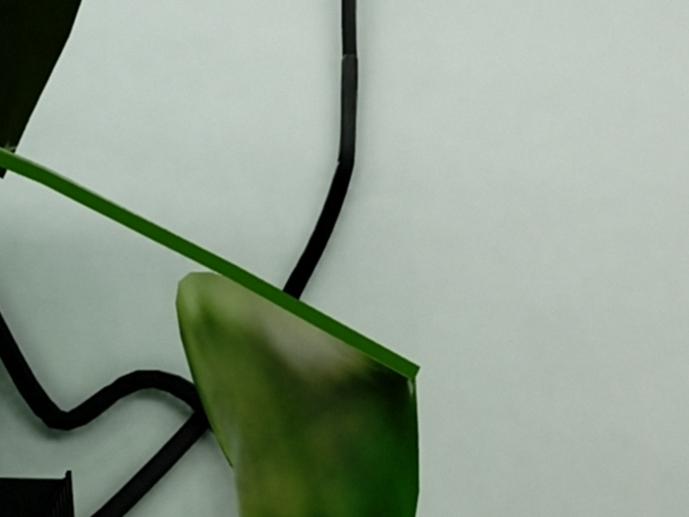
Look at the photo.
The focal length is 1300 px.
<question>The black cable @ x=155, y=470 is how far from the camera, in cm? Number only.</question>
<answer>27.2</answer>
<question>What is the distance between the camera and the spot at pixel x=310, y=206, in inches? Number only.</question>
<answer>12.5</answer>
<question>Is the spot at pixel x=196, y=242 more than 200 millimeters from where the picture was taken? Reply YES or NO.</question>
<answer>YES</answer>
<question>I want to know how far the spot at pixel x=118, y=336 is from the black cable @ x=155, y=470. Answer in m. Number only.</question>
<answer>0.039</answer>
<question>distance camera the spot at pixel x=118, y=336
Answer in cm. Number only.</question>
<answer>29.7</answer>
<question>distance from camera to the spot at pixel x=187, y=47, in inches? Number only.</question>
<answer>13.9</answer>
